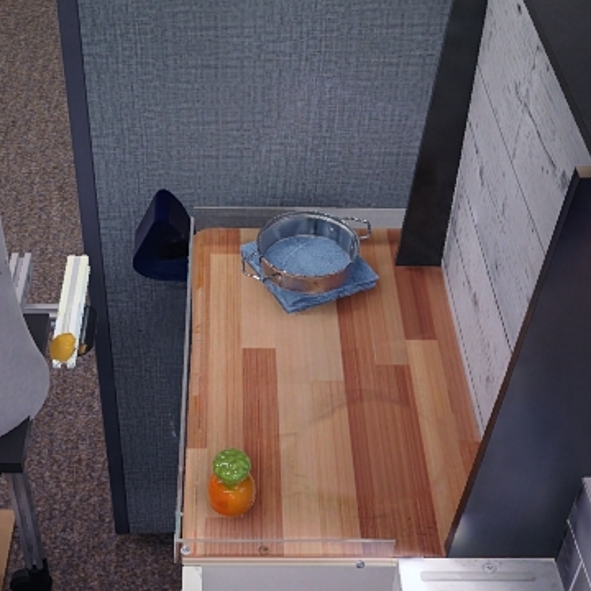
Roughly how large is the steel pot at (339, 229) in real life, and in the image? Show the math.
Physical size ≈ 9.8 cm
Edges: (256, 244), (354, 259)
Size in pixels = √((354 − 256)² + (259 − 244)²) = 99 px
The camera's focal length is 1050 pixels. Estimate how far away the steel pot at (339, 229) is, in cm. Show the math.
Depth = focal length × physical size ÷ size in pixels = 1050 × 9.8 ÷ 99 = 103.9 cm
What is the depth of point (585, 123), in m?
0.57
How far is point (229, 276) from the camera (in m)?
1.02
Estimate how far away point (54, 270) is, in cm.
183.5
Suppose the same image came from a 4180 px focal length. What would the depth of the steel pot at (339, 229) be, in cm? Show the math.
Depth = focal length × physical size ÷ size in pixels = 4180 × 9.8 ÷ 99 = 413.8 cm
